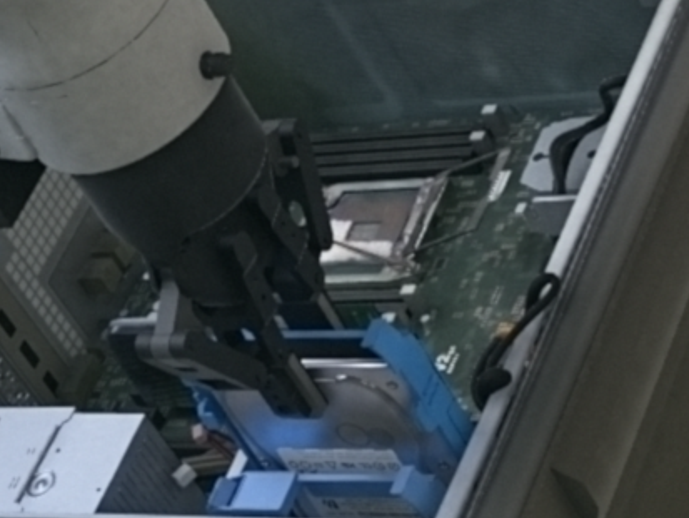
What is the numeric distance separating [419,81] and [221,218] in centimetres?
47.5

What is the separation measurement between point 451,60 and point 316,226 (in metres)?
0.395

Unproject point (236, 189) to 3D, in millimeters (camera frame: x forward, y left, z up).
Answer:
(1092, 43, 27)

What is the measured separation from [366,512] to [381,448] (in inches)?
2.13

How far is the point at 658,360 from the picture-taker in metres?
1.222

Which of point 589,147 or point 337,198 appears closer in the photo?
point 589,147

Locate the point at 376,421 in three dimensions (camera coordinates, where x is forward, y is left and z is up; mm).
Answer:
(1184, -13, -69)

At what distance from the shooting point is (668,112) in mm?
1272

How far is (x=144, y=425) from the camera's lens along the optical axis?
1293mm

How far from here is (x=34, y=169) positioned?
3.691 feet

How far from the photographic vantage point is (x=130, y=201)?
3.554ft

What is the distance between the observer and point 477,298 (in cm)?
147.5

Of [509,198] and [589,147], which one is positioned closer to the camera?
[589,147]

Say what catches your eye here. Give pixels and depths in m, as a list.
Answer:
- blue drive caddy [261,498]: 1.223 m
- cable [492,376]: 1.189 m

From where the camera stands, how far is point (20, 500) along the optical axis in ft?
4.226

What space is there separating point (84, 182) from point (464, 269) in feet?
1.450

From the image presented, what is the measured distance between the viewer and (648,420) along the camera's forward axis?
4.039 ft
